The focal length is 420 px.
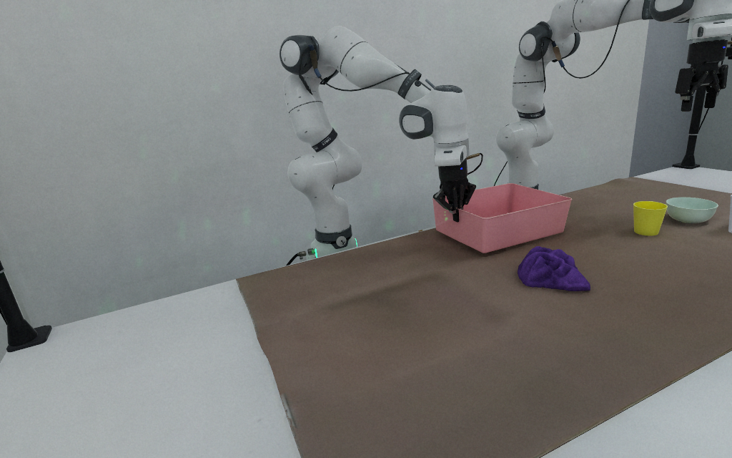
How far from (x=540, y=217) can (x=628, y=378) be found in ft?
1.844

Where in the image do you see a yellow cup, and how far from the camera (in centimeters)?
(645, 219), 111.9 centimeters

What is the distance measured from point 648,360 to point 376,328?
466 mm

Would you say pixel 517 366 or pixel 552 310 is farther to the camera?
pixel 552 310

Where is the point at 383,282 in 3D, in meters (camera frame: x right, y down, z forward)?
(0.043, 0.130, 1.017)

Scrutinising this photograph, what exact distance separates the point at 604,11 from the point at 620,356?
40.43 inches

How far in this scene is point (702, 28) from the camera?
0.970m

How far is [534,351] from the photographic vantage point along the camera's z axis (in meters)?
0.723

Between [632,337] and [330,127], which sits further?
[330,127]

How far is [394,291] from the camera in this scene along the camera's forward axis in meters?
0.968

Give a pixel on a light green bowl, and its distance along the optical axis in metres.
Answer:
[692, 207], 1.241 metres

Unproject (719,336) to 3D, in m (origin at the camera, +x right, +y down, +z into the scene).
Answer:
(0.610, 0.186, 0.717)

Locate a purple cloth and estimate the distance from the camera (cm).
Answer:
(538,266), 93.3 cm

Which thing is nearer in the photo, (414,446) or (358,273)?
(414,446)

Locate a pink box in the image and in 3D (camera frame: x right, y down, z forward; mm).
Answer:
(530, 220), at (445, -22, 1123)

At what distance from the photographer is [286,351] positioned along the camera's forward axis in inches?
30.92

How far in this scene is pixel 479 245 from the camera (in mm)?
1095

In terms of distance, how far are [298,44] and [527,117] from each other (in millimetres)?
917

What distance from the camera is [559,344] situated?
735 mm

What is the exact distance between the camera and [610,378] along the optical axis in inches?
25.44

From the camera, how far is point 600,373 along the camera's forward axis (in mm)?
658
